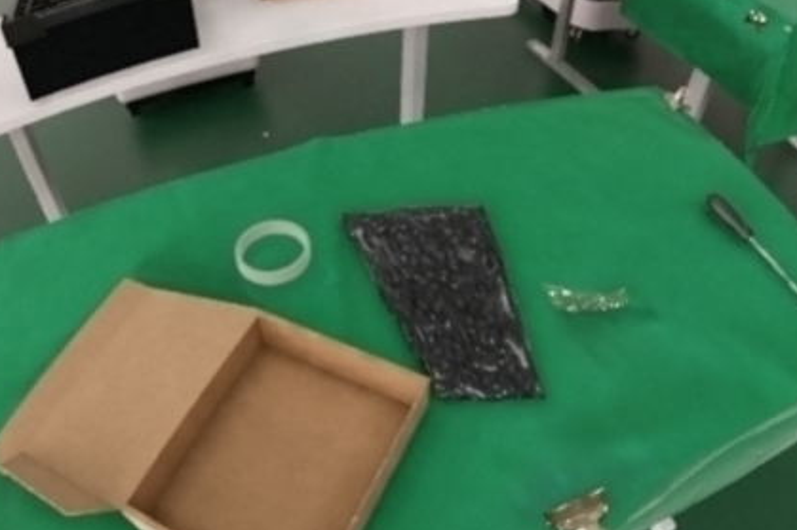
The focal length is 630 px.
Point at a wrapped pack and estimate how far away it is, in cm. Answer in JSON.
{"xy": [453, 268], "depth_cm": 69.9}
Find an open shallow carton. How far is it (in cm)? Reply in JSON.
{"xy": [278, 511], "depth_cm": 53.5}
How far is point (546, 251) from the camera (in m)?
0.740
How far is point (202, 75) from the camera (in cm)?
198.5
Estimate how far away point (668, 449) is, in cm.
59.4
